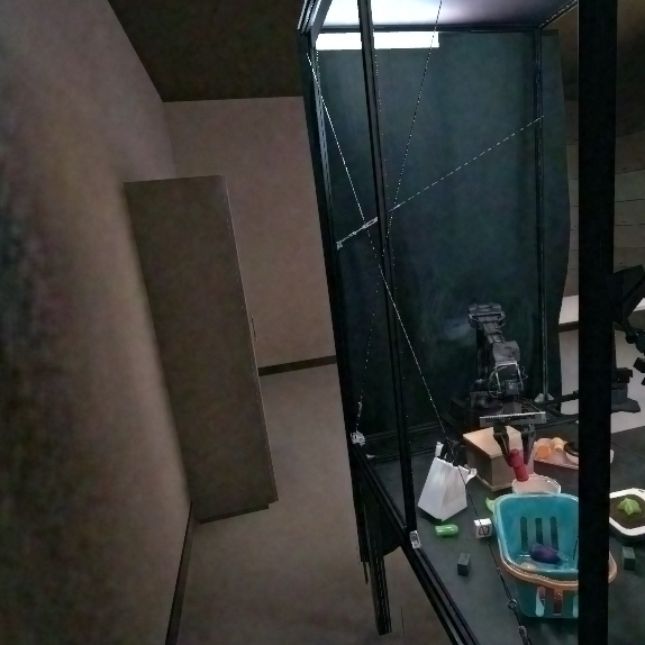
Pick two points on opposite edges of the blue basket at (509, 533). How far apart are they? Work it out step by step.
Real span ≈ 26.0 cm
Edge pixels: (535, 489), (535, 616)
Span in pixels = 616 - 489 = 127 px
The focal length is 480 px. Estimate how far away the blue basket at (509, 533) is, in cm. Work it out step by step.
Distance = focal length × real span / span in pixels = 480 × 26.0 / 127 = 98.3 cm
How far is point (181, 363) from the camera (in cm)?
242.2
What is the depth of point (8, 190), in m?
1.103
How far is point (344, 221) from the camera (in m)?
1.515
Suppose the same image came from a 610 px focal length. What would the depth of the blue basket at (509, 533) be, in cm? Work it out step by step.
Distance = focal length × real span / span in pixels = 610 × 26.0 / 127 = 124.9 cm
